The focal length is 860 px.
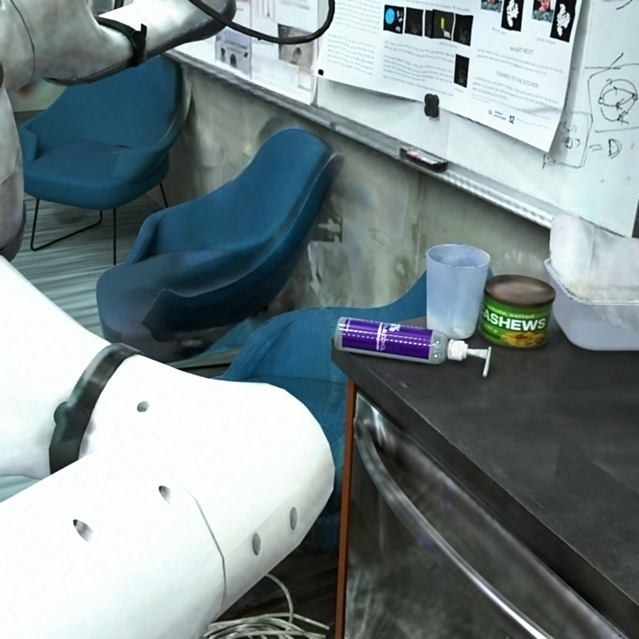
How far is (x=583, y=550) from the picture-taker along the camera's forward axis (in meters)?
0.85

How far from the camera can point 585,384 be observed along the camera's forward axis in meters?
1.15

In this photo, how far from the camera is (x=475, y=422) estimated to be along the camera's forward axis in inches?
41.73

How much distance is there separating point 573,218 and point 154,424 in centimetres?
100.0

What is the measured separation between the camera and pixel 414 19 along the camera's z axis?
7.111 feet

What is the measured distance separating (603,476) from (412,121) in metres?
1.51

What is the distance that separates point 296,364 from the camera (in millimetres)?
2049

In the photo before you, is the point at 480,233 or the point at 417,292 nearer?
the point at 417,292

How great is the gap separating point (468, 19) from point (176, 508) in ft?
6.00

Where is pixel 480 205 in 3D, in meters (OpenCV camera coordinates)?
(0.399, -0.282, 2.138)

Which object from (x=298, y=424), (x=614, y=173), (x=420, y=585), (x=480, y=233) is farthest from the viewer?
(x=480, y=233)

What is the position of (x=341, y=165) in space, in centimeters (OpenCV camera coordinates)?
(5.8, -41.5, 233.0)

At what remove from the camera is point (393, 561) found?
1.19m

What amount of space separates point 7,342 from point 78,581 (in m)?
0.14

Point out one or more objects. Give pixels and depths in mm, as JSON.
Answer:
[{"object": "purple pump bottle", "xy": [434, 342], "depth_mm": 1164}, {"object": "translucent cup", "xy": [457, 313], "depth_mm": 1231}, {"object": "translucent plastic tub", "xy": [595, 327], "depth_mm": 1201}]

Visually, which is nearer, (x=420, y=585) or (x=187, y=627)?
(x=187, y=627)

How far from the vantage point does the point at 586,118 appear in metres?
1.75

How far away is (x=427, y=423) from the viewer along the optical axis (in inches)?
41.75
